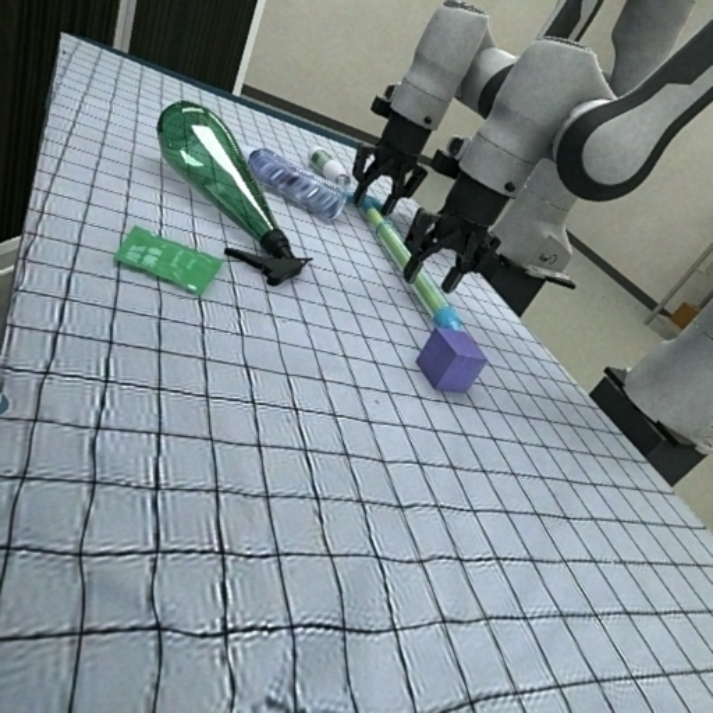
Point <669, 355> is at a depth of 32.5 inches.
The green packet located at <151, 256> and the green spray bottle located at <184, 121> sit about 10.1 inches from each other.
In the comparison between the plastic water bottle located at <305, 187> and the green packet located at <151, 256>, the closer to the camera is the green packet.
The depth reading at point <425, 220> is 28.5 inches.
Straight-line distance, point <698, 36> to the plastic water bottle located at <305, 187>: 21.1 inches.
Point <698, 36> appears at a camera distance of 20.9 inches.
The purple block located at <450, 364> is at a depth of 23.6 inches.
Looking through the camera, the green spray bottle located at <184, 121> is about 28.3 inches away.
